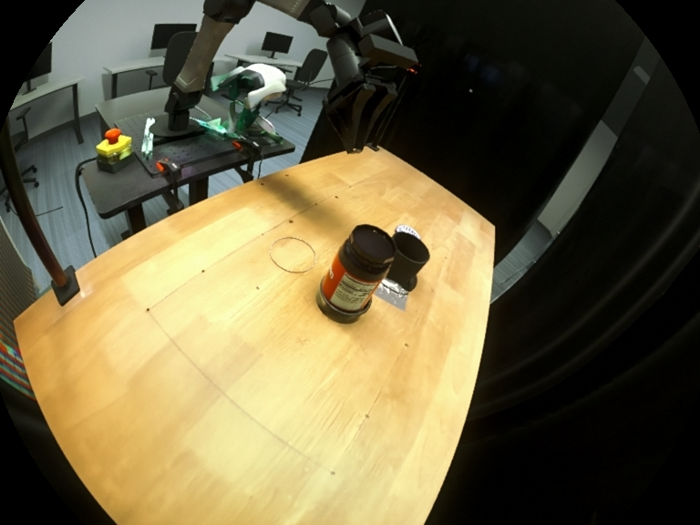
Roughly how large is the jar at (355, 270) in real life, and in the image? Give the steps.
Real size ~ 12.5 cm
Endpoints: (331, 306), (384, 230)
Size in the image = sqrt((384 - 331)**2 + (306 - 230)**2) = 93 px
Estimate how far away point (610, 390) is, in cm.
28.4
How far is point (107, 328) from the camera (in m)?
0.22
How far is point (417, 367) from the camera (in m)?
0.36
